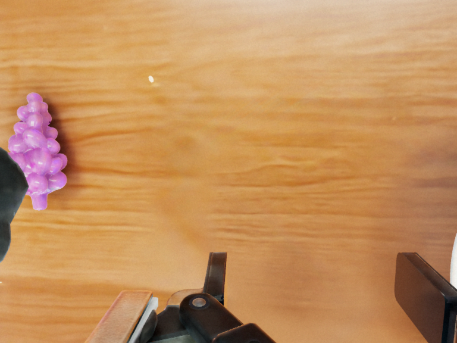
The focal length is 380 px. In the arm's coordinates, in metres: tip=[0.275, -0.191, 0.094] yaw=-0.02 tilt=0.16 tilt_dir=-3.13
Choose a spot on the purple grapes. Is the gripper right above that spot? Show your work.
Purple grapes: at (28, 146)
Where the gripper would land: (304, 198)
Error right in the image ≈ -0.191 m
Error up in the image ≈ 0.038 m
Image right, in the arm's axes = (cos(yaw), sin(yaw)) = (cos(-0.02), sin(-0.02)) = (1.000, -0.020)
Image up, in the arm's axes = (-sin(yaw), cos(yaw)) = (0.020, 1.000)
Move = error right · image right + error up · image up = -0.191 · (1.000, -0.020) + 0.038 · (0.020, 1.000) = (-0.190, 0.042) m
Target = tip + move = (0.275, -0.191) + (-0.190, 0.042) = (0.085, -0.149) m
Distance to move = √((-0.190)² + 0.042²) = 0.195 m
Lined up (within 0.02 m)? 0.195 ≥ 0.02, so no
